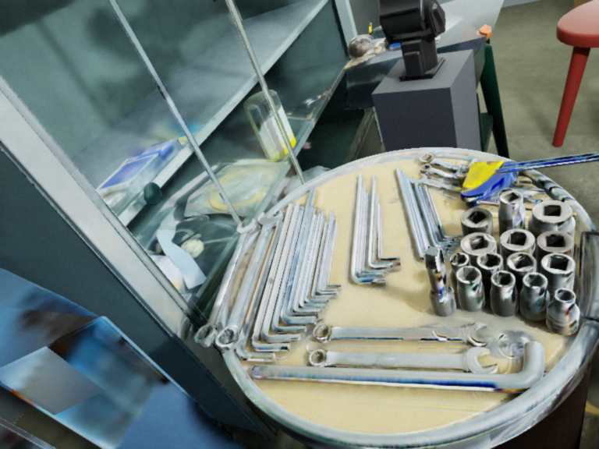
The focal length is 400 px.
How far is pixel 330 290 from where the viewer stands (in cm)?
42.9

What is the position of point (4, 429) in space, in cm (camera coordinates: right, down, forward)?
(-31.3, 21.7, 42.4)

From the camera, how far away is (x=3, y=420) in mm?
447

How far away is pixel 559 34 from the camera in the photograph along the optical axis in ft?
3.824

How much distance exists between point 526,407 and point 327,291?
0.207 meters

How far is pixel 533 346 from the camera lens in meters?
0.304

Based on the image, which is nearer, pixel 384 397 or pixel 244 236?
pixel 384 397

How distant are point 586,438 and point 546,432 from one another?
543 mm

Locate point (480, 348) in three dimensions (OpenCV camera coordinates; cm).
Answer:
(14.7, 10.1, 32.4)

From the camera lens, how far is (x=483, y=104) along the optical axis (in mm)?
1674

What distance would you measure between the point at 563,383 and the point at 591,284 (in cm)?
10.2

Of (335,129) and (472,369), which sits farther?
(335,129)

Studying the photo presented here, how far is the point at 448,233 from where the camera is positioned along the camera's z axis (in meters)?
0.436

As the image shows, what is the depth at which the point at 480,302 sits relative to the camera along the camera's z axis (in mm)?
347

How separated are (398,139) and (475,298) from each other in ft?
1.577

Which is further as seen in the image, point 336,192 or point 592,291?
point 336,192

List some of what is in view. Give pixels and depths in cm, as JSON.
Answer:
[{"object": "large spanner", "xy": [239, 303], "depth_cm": 45.0}, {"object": "combination spanner", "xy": [453, 335], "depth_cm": 34.1}]

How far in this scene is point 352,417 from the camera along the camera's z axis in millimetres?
325
